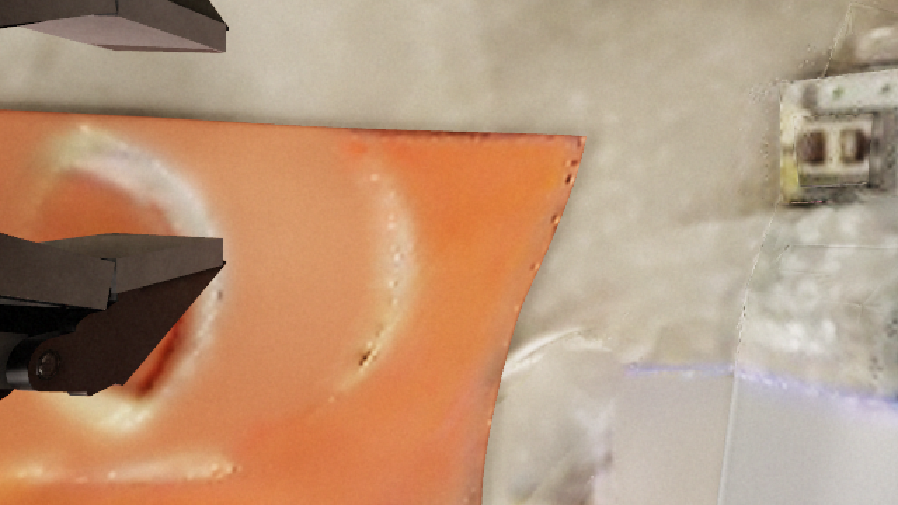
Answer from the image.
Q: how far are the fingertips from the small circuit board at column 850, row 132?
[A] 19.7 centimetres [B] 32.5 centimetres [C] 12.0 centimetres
A
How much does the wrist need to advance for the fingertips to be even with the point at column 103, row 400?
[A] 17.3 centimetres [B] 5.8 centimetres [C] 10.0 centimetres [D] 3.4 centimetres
D
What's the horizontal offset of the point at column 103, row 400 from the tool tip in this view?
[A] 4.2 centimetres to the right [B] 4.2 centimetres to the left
B
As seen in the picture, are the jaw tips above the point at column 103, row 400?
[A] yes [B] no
A
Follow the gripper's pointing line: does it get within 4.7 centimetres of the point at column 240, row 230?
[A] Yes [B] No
A
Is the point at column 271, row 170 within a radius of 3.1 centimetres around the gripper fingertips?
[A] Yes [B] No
B
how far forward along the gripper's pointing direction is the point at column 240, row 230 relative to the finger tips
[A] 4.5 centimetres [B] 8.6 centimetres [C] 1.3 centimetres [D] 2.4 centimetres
A
